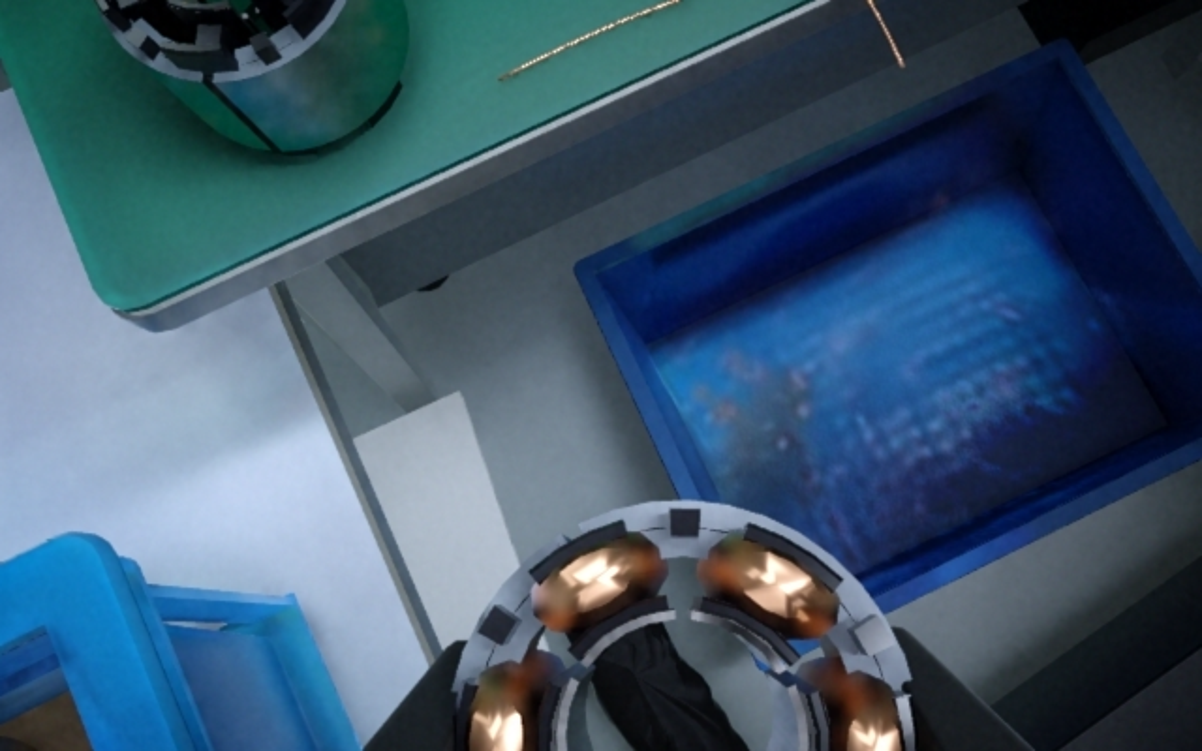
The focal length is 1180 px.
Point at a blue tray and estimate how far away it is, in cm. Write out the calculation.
Pixel: (909, 393)
Edges: (664, 468), (1184, 227)
Size in the image = √((1184 − 664)² + (468 − 227)²) = 573 px
Actual size ≈ 46.8 cm
Depth = focal length × actual size ÷ size in the image = 1180 × 46.8 ÷ 573 = 96.4 cm
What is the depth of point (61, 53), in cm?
19.2
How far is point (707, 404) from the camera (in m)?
1.068
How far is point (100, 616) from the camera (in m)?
0.222
